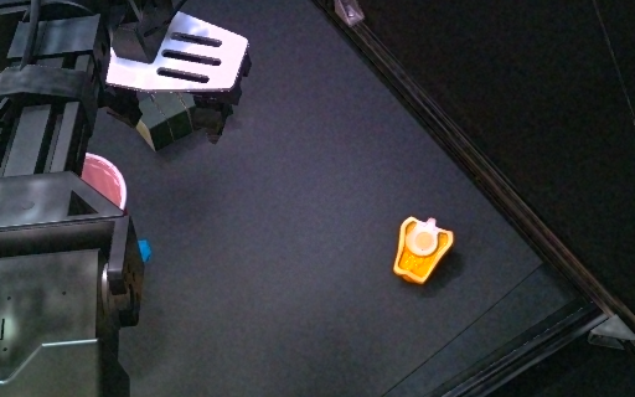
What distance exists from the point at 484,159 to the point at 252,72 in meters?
0.266

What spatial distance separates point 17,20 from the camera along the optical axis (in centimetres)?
52.2

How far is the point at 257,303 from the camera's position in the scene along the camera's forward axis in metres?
0.896

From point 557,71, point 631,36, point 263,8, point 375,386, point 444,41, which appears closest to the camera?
point 631,36

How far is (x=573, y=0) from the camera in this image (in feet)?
2.324

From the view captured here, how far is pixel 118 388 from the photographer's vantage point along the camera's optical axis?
14.10 inches

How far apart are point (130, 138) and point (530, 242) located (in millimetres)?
408

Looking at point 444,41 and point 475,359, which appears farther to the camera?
point 444,41

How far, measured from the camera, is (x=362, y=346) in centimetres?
86.7

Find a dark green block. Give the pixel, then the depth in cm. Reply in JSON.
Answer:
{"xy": [155, 129], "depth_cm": 97.0}

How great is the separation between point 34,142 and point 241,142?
0.562m

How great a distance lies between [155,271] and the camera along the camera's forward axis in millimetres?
920

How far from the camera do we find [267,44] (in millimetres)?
1067

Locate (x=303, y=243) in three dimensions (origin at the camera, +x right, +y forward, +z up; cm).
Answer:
(-1.3, 92.8, -4.2)

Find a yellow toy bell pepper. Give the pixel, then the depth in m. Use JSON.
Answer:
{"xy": [429, 245], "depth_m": 0.892}

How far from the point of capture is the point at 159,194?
0.967m

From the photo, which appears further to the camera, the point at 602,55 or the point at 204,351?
the point at 204,351

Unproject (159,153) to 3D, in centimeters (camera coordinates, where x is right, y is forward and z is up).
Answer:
(-15.8, 99.5, 4.5)

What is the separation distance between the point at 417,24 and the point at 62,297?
65.1cm
